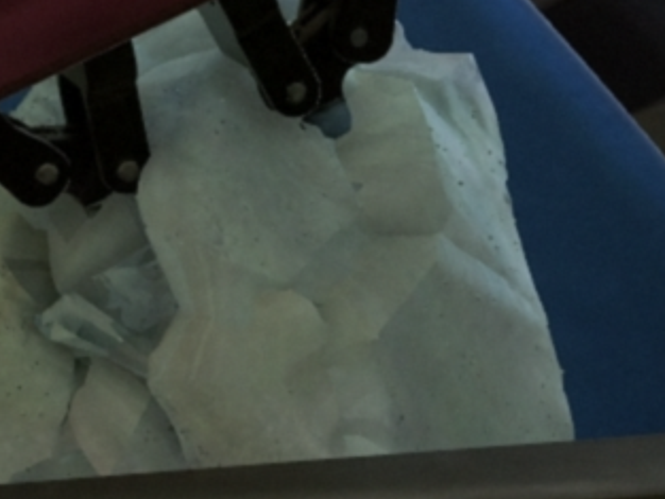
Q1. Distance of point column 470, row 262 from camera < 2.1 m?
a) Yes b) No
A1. a

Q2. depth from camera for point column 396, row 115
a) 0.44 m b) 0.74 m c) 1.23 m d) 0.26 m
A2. c

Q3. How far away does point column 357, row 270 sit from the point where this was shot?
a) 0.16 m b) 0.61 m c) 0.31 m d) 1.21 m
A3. d

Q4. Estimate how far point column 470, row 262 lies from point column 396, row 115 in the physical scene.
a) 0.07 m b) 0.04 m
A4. b

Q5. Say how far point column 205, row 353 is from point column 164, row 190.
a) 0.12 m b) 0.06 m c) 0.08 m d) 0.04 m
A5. d

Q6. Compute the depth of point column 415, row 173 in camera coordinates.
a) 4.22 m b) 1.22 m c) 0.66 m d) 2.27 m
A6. b

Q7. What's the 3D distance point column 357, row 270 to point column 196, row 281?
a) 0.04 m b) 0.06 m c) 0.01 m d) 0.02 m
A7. a

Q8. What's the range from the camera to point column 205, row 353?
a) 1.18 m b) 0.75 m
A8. a

